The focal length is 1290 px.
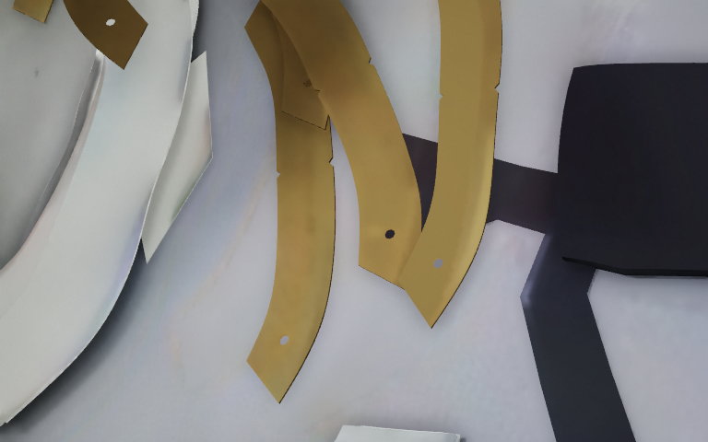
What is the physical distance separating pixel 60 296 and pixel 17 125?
0.13 m

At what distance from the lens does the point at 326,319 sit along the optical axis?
0.59m

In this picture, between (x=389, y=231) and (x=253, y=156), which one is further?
(x=253, y=156)

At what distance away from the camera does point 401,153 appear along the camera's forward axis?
0.61 metres

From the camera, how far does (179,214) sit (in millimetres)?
651

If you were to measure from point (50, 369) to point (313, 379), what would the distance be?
13.7cm

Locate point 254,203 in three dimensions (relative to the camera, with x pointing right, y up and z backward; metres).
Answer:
(-0.049, 0.009, -0.635)

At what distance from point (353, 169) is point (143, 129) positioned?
121 millimetres

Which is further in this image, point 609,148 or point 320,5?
point 320,5

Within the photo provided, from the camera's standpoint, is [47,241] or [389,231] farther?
[47,241]

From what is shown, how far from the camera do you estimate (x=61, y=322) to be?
2.090ft

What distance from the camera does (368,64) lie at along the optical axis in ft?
2.08

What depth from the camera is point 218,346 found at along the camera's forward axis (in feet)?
2.01

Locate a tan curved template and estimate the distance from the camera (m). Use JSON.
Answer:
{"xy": [308, 157], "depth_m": 0.631}

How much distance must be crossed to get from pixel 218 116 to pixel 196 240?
69 mm

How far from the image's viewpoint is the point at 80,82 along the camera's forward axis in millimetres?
714

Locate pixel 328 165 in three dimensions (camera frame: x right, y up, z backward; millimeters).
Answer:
(-12, 27, -624)

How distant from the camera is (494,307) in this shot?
22.18 inches
